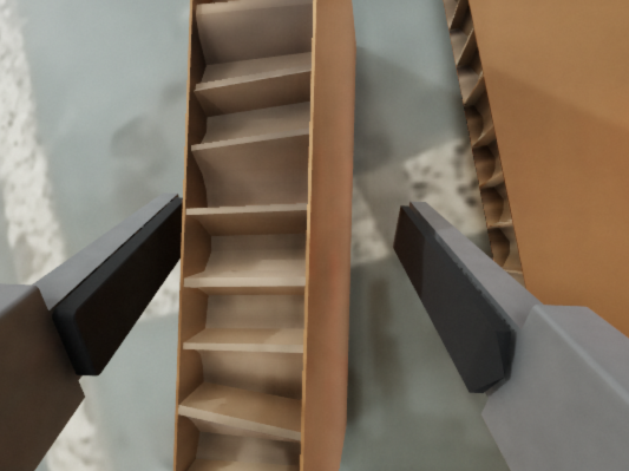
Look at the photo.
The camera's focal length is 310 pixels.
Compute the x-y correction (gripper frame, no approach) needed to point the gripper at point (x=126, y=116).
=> 10.1 centimeters left; 1.5 centimeters up.
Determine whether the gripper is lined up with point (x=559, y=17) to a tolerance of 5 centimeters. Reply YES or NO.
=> NO.
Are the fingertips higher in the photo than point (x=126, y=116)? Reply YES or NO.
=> NO.
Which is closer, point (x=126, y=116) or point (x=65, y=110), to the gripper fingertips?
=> Point (x=126, y=116).
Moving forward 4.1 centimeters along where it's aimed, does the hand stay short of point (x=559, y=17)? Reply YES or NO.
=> YES.
